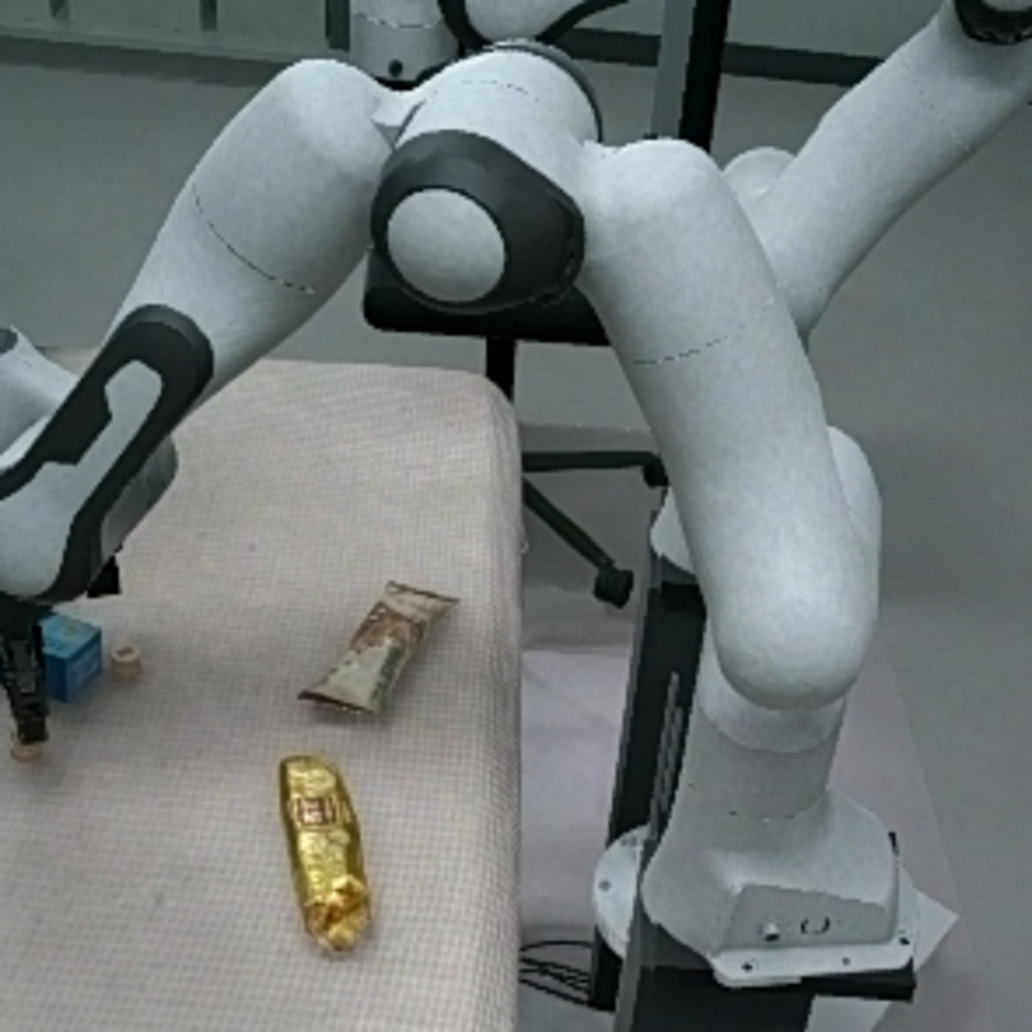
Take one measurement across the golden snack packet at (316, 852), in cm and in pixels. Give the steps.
Real size ≈ 5.3 cm
Edges: (290, 858), (359, 844)
Size in the image = √((359 − 290)² + (858 − 844)²) = 70 px
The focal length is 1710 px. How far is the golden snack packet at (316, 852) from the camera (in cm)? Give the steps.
Depth = focal length × real size / size in the image = 1710 × 5.3 / 70 = 129.5 cm
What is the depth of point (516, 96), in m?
0.982
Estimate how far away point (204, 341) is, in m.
1.046
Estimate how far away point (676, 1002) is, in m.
1.355
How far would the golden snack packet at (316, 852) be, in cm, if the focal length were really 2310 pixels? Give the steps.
Depth = focal length × real size / size in the image = 2310 × 5.3 / 70 = 174.9 cm
